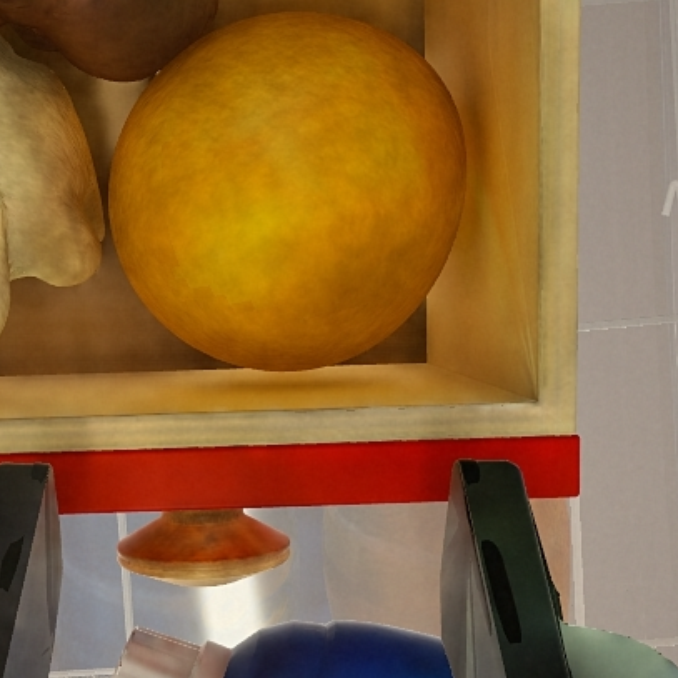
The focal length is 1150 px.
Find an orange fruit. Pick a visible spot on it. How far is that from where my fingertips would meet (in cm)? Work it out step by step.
Where the fingertips would meet: pixel (251, 500), depth ~ 14.6 cm
Orange fruit: pixel (250, 187), depth ~ 18.6 cm
Forward = object depth - fingertip depth = 18.6 - 14.6 = 4.0 cm
Right of the fingertips ~ 0.0 cm
Down from the fingertips ~ -4.9 cm
Straight-line distance = sqrt(forward**2 + right**2 + down**2) = sqrt(4.0**2 + 0.0**2 + (-4.9)**2) = 6.3 cm
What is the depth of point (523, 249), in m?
0.17
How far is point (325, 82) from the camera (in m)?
0.19
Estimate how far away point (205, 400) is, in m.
0.18
